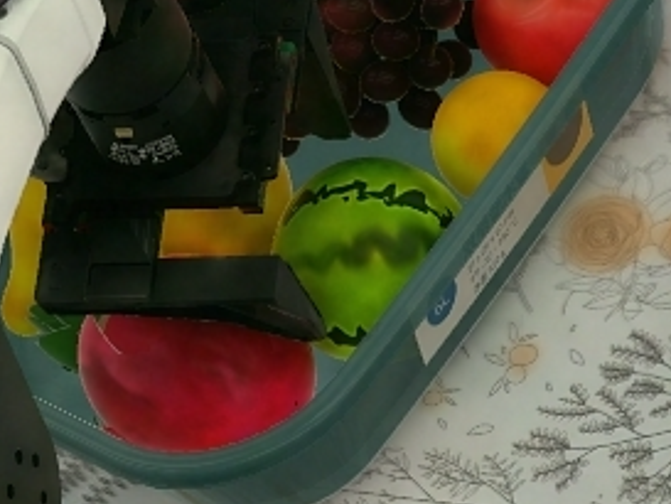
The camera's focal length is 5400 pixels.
camera range to the spot at pixel (x=116, y=131): 2.14 m.
depth reading for the spot at pixel (x=333, y=119): 2.27 m.
estimated depth of the spot at pixel (x=608, y=170): 2.33 m.
range to the spot at pixel (x=507, y=485): 2.26 m.
est. distance the spot at pixel (x=116, y=131) to the spot at pixel (x=288, y=212): 0.15 m.
